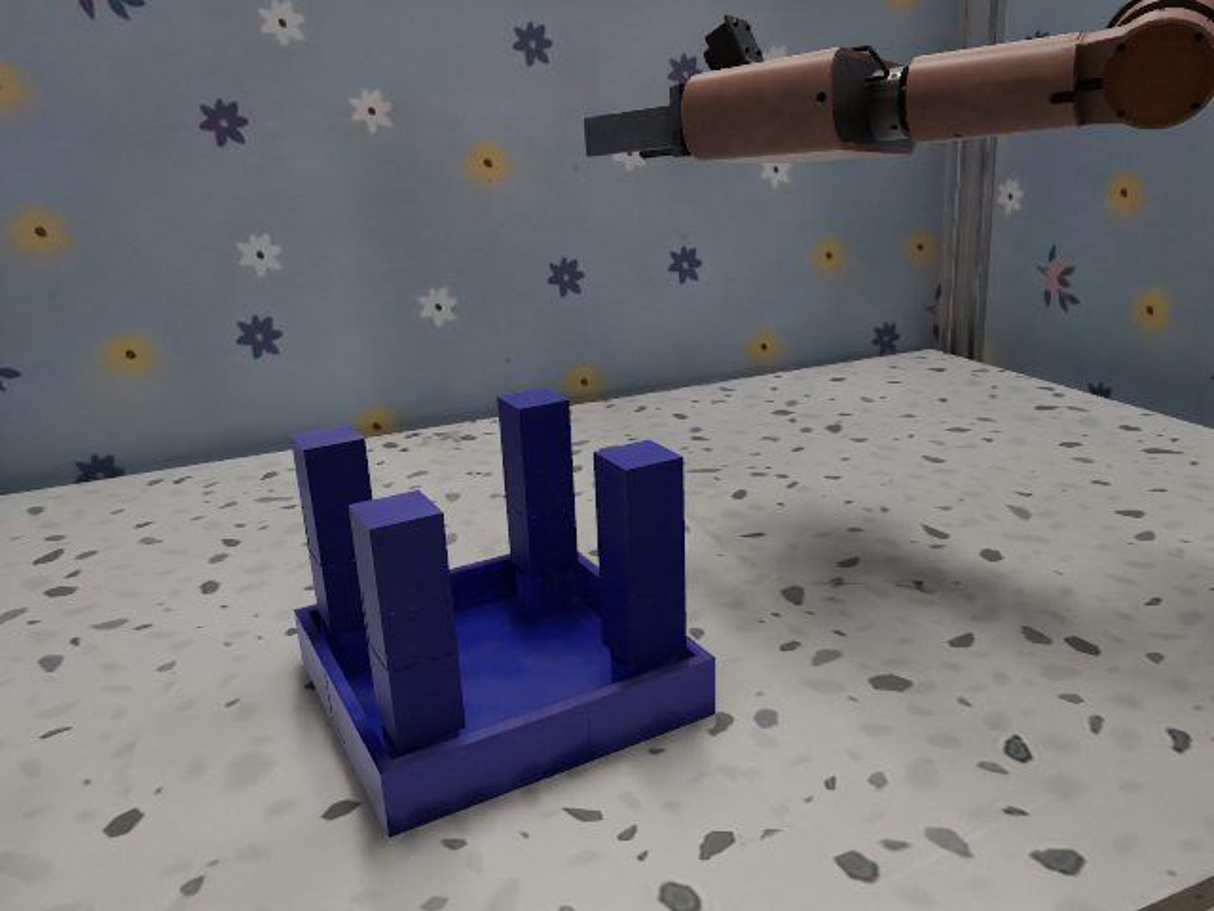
Q1. Along its longest axis, how long is the blue leg located at x=389, y=577? In centimetres, please. Roughly is fine.
A1. 10 cm.

